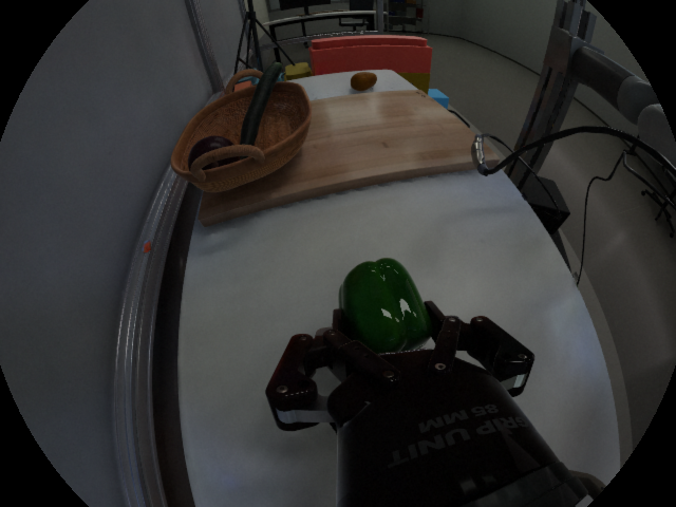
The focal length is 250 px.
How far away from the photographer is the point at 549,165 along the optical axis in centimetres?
123.7

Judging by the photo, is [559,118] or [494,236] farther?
[559,118]

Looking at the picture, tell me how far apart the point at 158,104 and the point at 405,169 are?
28.82 inches

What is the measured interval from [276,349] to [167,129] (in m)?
0.738

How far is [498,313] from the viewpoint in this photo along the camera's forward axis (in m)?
0.257

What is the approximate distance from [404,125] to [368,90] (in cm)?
28.8

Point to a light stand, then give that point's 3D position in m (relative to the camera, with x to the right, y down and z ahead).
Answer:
[254, 26], at (-0.383, -1.035, 0.731)

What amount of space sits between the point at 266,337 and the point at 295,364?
16.7cm

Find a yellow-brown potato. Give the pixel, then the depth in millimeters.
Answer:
(369,77), 591 millimeters

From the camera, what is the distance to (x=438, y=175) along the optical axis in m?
0.394

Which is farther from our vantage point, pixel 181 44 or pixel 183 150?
pixel 181 44

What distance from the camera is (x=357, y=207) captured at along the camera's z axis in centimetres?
36.4

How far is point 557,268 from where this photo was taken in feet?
0.908

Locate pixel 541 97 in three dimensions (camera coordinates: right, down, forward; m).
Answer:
(0.561, -0.430, 0.410)

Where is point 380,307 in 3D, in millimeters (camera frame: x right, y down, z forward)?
(30, 38, 166)

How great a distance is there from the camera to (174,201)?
53.2 centimetres

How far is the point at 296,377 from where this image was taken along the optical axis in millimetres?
108

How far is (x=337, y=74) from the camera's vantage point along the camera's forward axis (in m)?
0.744

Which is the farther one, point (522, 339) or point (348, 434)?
point (522, 339)

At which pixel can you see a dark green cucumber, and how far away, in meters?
(251, 125), 0.409 meters
